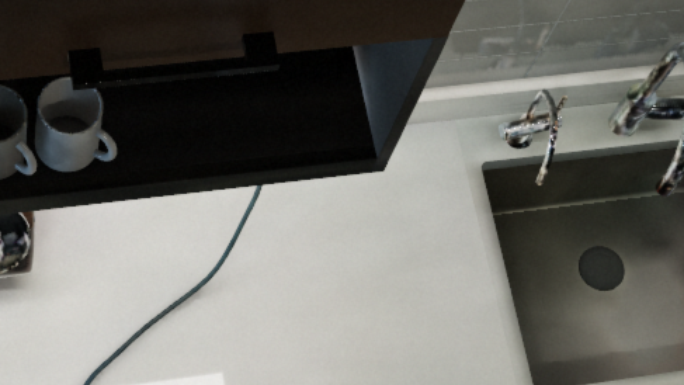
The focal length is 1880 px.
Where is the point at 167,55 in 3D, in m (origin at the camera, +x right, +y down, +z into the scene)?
(-0.191, -0.150, 2.058)

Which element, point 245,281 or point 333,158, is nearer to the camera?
point 333,158

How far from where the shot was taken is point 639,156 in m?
3.35

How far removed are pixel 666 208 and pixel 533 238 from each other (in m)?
0.27

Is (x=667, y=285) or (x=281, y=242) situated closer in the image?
(x=281, y=242)

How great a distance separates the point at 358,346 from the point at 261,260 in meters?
0.21

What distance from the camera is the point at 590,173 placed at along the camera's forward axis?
3.38 meters

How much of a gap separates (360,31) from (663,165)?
1.44 metres

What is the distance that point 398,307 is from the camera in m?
3.10

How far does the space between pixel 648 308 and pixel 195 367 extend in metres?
0.91

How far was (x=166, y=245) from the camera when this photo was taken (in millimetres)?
3067

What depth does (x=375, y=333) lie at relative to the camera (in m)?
3.07

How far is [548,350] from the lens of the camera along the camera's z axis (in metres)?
3.37

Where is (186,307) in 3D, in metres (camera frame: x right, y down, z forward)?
(-0.251, 0.184, 3.032)

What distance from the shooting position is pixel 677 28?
10.231 ft

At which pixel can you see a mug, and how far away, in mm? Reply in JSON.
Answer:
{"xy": [66, 151], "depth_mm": 2315}

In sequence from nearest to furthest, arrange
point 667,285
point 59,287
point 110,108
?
point 110,108
point 59,287
point 667,285

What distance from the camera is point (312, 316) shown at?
3.06 meters
